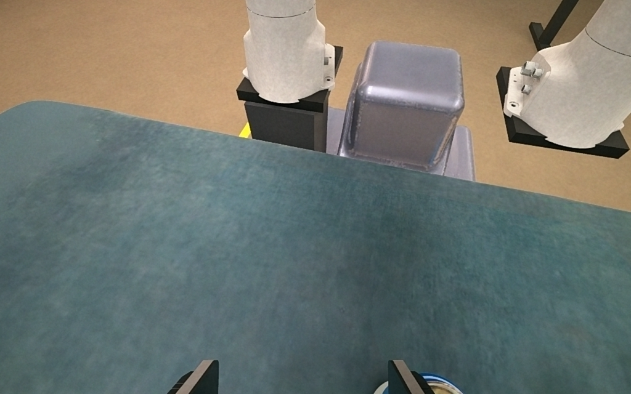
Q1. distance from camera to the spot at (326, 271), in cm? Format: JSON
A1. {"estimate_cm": 36.9}

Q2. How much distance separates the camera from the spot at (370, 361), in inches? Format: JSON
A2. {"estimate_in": 12.3}

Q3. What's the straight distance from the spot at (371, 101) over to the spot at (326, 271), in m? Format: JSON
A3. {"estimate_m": 0.345}

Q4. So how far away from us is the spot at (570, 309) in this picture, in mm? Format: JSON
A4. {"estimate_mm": 342}

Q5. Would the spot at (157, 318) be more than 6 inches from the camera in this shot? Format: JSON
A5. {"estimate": true}

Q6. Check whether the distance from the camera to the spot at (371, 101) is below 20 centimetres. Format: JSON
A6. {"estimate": false}

